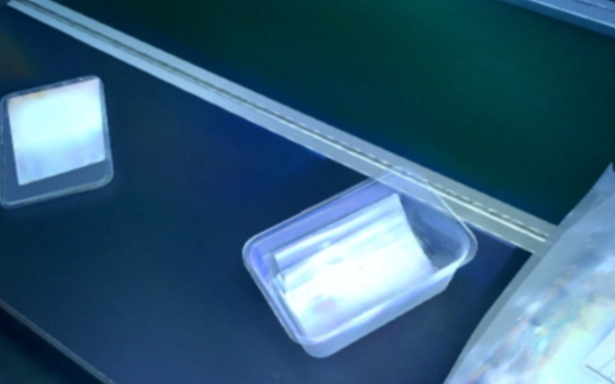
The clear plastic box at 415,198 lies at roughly 617 millimetres from the camera.
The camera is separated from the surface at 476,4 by 866 millimetres.
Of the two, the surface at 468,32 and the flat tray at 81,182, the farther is the surface at 468,32.
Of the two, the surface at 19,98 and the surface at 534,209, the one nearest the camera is the surface at 534,209.
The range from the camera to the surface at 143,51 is 836 millimetres.
